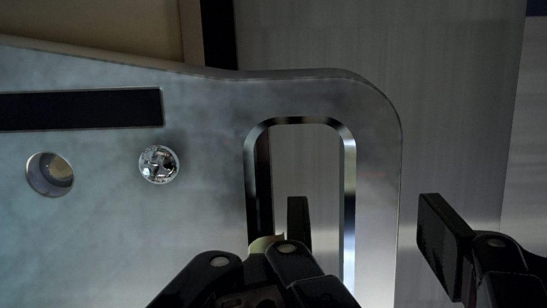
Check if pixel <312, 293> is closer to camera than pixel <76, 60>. Yes
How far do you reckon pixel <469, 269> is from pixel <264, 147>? 0.076 metres
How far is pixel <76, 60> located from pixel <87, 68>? 0.004 metres
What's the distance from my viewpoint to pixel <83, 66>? 0.135 metres
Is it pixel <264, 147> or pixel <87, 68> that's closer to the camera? Pixel <87, 68>
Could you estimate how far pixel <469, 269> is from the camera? 0.126 metres
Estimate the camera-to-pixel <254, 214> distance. 0.151 metres
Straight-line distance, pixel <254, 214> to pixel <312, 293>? 0.057 metres
